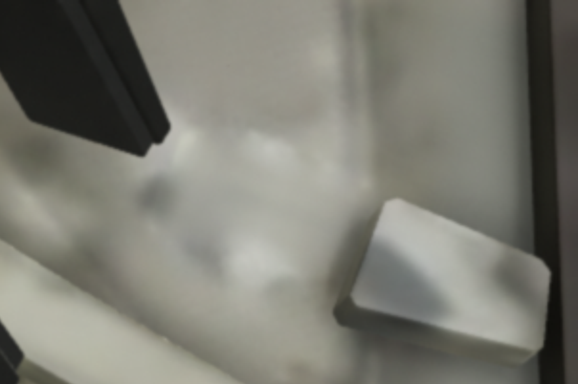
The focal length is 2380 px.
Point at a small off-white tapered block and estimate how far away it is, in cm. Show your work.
Location: (431, 281)
Edge pixels: (354, 256), (545, 327)
Size in pixels = √((545 - 354)² + (327 - 256)²) = 204 px
Real size ≈ 3.5 cm
Depth = focal length × real size / size in pixels = 2380 × 3.5 / 204 = 40.8 cm
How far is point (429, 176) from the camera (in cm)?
42.6
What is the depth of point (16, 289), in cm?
40.0
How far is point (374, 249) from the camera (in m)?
0.409
